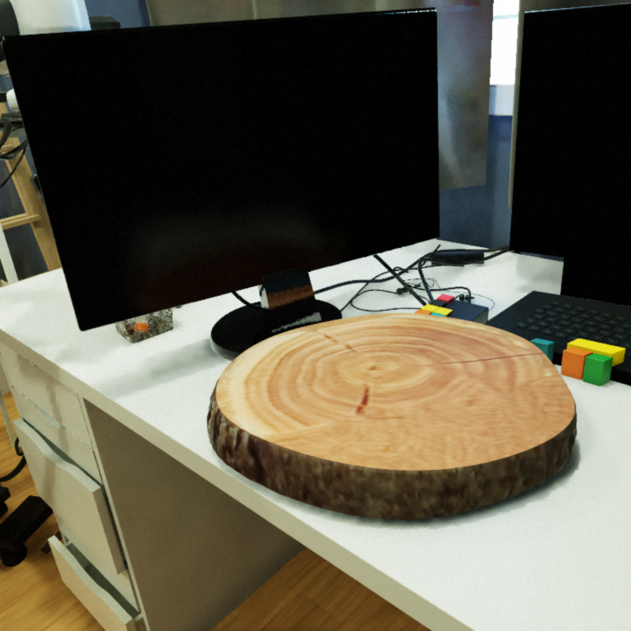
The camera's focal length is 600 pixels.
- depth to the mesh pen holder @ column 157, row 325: 939 mm
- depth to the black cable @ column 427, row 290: 990 mm
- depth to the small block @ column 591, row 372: 723 mm
